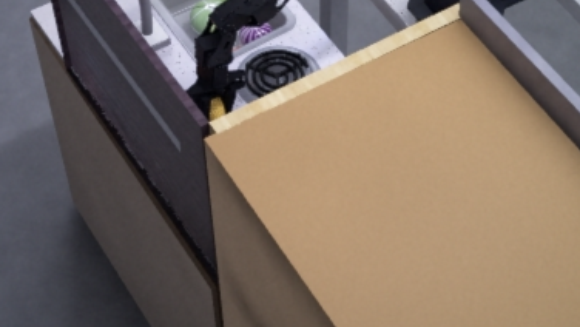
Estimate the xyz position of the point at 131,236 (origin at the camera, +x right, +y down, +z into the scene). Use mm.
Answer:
(-264, 122, 2343)

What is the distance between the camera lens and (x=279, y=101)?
5.607 feet

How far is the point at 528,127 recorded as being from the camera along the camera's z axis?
5.507 ft

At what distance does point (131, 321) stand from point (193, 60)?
0.582 metres

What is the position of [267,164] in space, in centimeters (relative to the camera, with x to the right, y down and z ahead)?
(-2.6, 0.1, 165.2)

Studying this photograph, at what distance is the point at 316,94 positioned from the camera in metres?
1.714

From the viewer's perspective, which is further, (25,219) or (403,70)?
(25,219)

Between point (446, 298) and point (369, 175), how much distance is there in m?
0.185

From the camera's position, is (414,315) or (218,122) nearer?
(414,315)

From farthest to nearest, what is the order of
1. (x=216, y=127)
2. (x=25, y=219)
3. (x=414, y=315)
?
(x=25, y=219)
(x=216, y=127)
(x=414, y=315)

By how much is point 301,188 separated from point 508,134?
0.257m

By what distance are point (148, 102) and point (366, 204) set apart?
418 mm

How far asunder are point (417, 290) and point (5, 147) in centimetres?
146.2

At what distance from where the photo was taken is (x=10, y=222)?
2701 millimetres

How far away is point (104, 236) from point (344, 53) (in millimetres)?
586

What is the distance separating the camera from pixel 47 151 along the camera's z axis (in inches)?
110.32

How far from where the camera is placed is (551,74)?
65.41 inches

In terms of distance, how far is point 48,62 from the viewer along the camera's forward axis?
2322 mm

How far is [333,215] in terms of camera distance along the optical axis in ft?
5.272

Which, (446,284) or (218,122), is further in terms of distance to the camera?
(218,122)

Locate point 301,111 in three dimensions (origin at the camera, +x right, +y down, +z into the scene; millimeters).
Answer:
(14, -62, 1698)

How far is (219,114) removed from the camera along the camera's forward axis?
2.087 metres

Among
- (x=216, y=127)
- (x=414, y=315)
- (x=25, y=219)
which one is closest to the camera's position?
(x=414, y=315)
